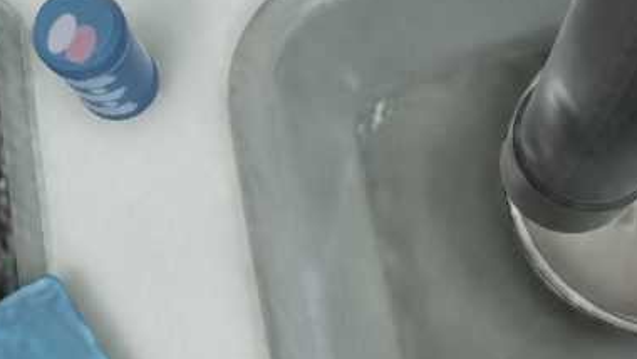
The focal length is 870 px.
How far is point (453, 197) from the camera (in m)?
0.287
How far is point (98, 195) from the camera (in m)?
0.226
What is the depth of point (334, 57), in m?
0.257
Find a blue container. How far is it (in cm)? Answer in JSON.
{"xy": [118, 86], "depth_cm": 21.1}
